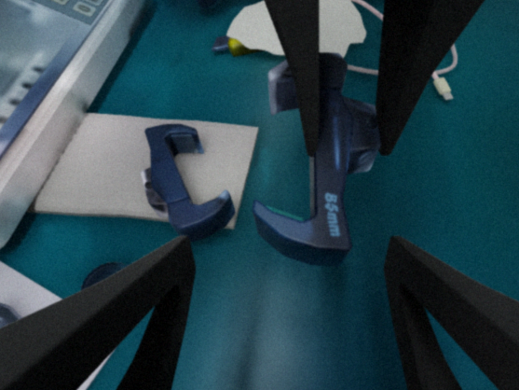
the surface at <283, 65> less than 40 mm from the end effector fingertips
Nope
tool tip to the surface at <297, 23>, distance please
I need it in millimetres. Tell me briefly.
65 mm in a straight line.
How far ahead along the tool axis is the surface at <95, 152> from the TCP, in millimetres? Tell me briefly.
Estimated 154 mm.
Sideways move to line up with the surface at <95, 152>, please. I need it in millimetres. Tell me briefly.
Roughly 149 mm to the left.
